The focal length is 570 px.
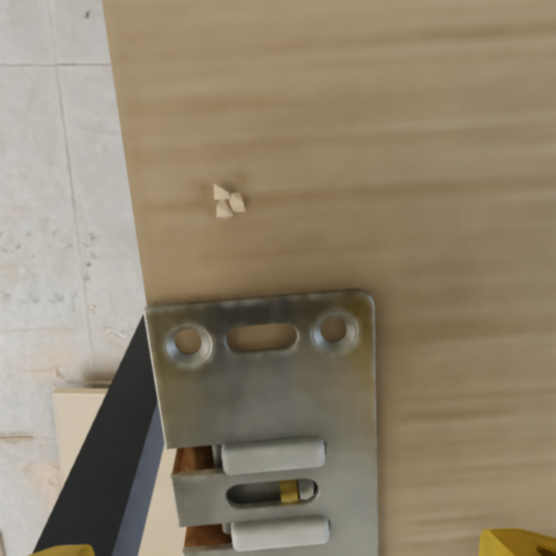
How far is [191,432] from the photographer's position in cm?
9.6

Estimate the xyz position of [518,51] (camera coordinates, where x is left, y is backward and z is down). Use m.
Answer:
(-0.034, -0.080, -0.032)

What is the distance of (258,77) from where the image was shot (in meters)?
0.079

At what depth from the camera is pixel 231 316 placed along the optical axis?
8.9cm

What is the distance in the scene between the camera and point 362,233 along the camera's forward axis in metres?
0.087

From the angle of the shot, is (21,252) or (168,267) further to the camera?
(21,252)

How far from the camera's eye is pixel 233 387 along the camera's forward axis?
94mm

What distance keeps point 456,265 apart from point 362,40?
37mm

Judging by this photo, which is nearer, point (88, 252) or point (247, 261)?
point (247, 261)

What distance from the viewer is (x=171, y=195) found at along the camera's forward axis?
84mm

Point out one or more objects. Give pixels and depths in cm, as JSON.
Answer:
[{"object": "silver hinge plate", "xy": [276, 453], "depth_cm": 9.6}]

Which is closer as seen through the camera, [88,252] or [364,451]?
[364,451]

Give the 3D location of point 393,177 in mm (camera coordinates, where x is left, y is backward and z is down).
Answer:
(-17, -85, -15)

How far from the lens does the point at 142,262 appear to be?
87 mm

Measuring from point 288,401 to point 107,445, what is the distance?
318 mm

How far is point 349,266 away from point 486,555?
48mm

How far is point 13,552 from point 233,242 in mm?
1191

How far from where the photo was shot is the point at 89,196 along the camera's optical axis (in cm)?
84.1
